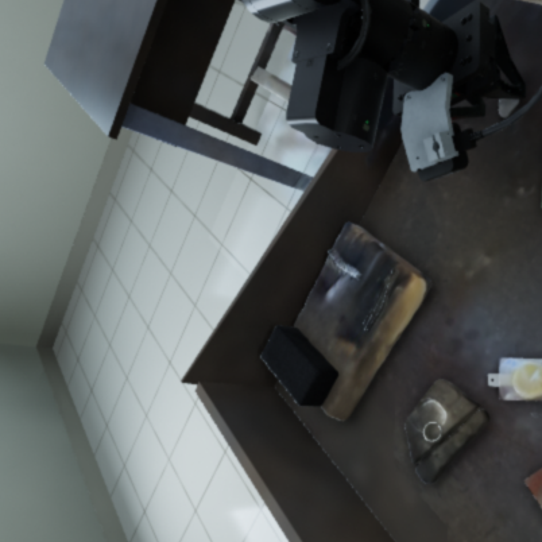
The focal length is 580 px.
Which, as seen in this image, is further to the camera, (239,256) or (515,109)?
(239,256)

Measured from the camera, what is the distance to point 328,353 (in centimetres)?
66.8

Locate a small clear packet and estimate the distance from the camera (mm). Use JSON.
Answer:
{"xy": [518, 376], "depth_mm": 497}

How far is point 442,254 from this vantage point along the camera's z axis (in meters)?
0.607

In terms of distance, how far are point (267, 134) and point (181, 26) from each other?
965 millimetres

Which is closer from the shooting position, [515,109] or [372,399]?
[515,109]

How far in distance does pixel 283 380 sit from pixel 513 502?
0.284 m

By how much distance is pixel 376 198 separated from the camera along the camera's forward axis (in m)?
0.704

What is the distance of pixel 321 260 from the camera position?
2.377 ft

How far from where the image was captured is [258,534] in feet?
6.484

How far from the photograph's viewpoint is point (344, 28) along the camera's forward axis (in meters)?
0.433

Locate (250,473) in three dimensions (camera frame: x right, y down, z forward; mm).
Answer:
(-21, 217, 606)

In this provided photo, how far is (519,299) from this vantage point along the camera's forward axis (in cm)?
52.4

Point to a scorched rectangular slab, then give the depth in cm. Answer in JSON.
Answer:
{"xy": [368, 291], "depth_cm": 63.5}

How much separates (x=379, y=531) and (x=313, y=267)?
32.0cm

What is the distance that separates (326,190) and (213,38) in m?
0.977

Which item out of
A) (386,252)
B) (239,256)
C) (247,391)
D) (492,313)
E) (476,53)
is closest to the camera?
(476,53)

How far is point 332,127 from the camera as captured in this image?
44.7 cm

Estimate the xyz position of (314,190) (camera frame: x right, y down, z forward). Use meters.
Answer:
(0.053, -0.090, 0.673)
